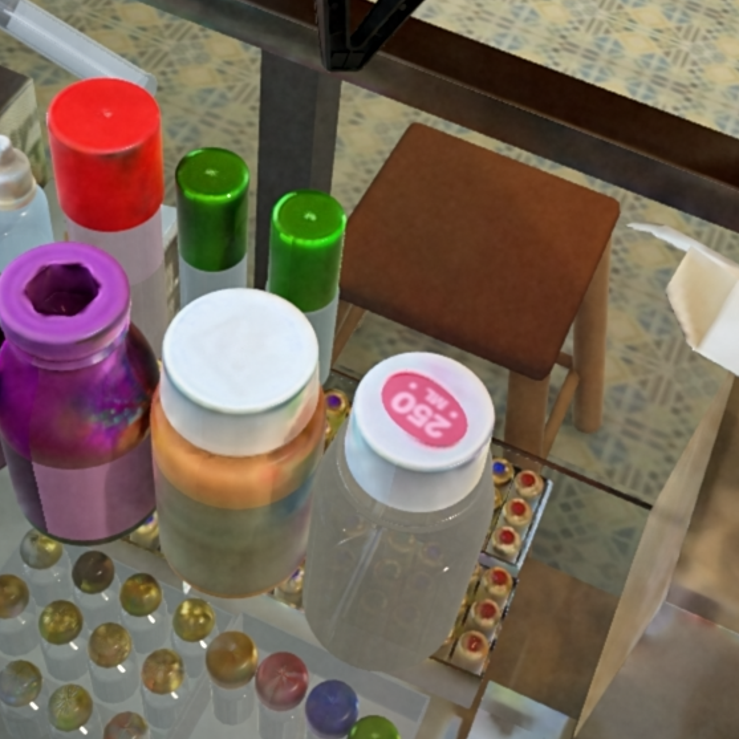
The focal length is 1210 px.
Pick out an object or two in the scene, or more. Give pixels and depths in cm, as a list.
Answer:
- white carton (735, 319): 49.0 cm
- clear syringe (4, 11): 57.2 cm

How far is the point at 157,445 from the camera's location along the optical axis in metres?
0.372

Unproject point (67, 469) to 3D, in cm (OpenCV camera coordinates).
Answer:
(-9.5, 3.1, 39.1)

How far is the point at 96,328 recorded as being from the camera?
353mm

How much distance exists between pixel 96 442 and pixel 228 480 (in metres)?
0.049

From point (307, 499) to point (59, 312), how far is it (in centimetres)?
9.8

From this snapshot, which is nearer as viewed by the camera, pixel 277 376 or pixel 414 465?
pixel 414 465

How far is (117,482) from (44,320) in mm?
75

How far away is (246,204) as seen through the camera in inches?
16.77

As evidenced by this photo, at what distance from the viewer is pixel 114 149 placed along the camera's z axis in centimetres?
37.9

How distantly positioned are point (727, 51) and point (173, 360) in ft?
6.589

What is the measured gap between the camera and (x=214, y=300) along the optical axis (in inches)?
14.24

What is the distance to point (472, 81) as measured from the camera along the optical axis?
59.9 centimetres

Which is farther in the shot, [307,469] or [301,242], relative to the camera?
[301,242]

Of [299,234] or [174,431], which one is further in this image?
[299,234]

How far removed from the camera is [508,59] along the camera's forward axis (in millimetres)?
612

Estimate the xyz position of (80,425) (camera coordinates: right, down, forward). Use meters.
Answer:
(-0.088, 0.017, 0.377)

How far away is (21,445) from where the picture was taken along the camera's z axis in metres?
0.387
